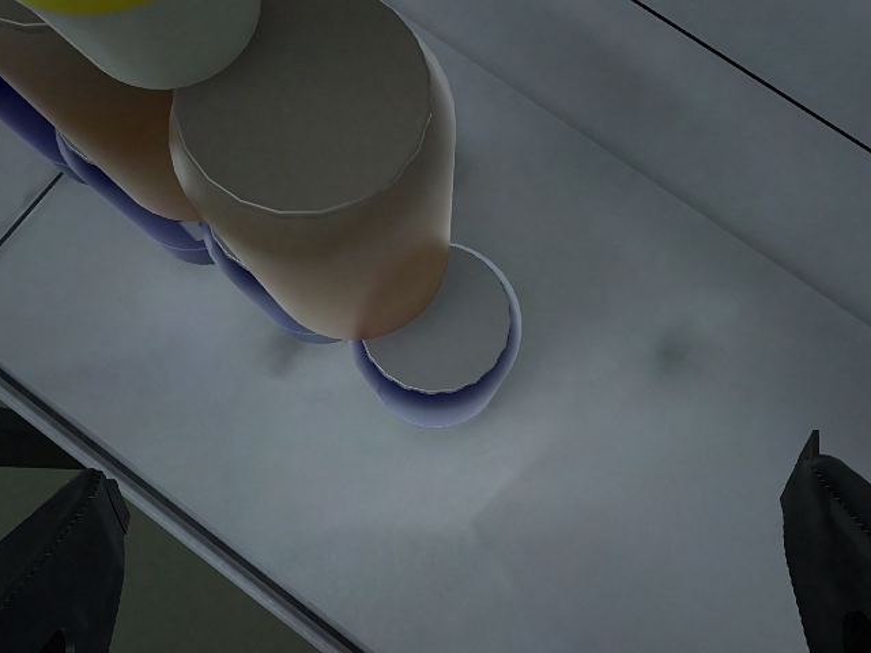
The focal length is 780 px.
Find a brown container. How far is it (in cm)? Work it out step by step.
Location: (300, 187)
Opposite edges: (232, 252), (442, 68)
Apparent span = √((442 - 232)² + (252 - 68)²) = 279 px
Actual span ≈ 6.2 cm
Distance = focal length × actual span / apparent span = 780 × 6.2 / 279 = 17.3 cm
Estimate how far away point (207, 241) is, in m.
0.29
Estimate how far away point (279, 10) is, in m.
0.17
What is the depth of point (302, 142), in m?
0.16
